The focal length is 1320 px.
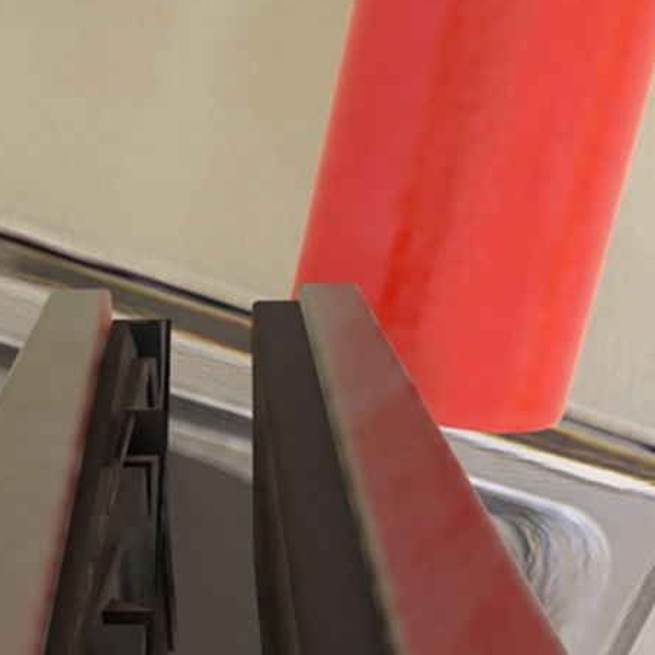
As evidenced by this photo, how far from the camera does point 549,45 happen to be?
125 mm

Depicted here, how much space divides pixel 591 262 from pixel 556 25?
0.025 meters

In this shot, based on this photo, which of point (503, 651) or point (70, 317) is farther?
point (70, 317)

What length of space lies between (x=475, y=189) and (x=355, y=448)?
0.071 metres

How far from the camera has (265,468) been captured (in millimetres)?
70

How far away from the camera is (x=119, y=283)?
23.7 cm

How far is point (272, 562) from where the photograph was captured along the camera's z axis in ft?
0.210

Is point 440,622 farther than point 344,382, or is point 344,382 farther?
point 344,382

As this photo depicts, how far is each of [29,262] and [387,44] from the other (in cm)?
11.6

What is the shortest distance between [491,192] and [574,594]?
0.191 m

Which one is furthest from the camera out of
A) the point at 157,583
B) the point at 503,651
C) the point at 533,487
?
the point at 533,487

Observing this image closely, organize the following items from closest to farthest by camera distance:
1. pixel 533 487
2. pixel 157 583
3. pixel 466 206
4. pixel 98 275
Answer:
pixel 157 583
pixel 466 206
pixel 98 275
pixel 533 487

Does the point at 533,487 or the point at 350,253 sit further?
the point at 533,487

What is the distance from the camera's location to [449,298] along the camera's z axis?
13.1 cm

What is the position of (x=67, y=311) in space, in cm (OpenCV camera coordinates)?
(-1.6, -0.1, 7.9)

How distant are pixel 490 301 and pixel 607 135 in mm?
20

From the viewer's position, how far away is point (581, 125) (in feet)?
0.422

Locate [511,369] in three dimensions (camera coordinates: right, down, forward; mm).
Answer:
(18, 4, 134)

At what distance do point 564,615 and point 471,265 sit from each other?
18.9 centimetres

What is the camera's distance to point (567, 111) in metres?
0.127

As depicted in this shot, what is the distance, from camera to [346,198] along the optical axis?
135mm

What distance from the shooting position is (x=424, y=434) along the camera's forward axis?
0.062 metres

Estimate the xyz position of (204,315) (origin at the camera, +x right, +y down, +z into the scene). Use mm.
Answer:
(-23, -2, 244)
